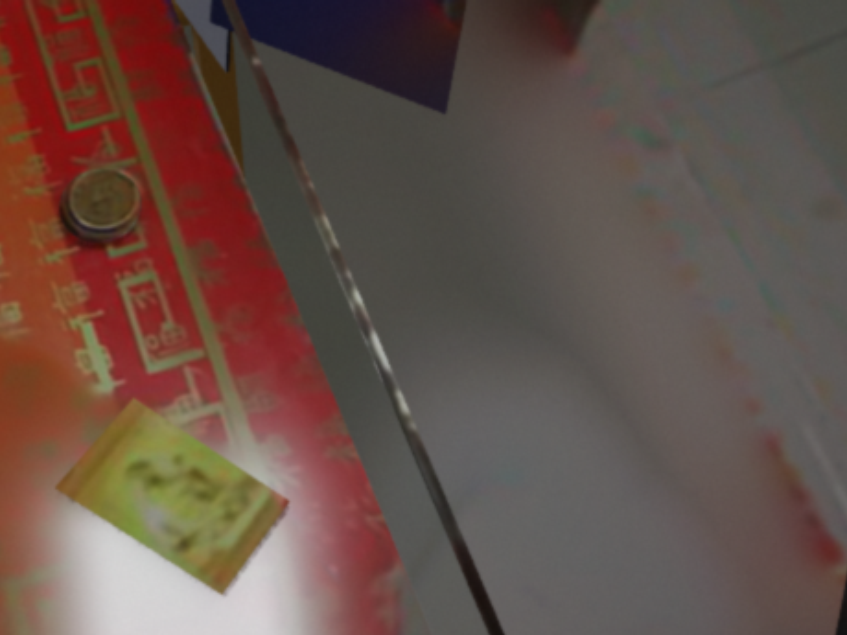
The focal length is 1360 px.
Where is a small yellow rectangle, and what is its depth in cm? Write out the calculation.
Location: (137, 459)
Opposite edges: (93, 442), (255, 549)
Size in the image = √((255 − 93)² + (549 − 442)²) = 194 px
Real size ≈ 5.5 cm
Depth = focal length × real size ÷ size in the image = 1360 × 5.5 ÷ 194 = 38.6 cm
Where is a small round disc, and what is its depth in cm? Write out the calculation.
Location: (96, 194)
Opposite edges: (59, 206), (141, 206)
Size in the image = 141 − 59 = 82 px
Real size ≈ 2.5 cm
Depth = focal length × real size ÷ size in the image = 1360 × 2.5 ÷ 82 = 41.5 cm
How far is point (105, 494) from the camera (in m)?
0.376
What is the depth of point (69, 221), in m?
0.406
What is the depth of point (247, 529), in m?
0.372
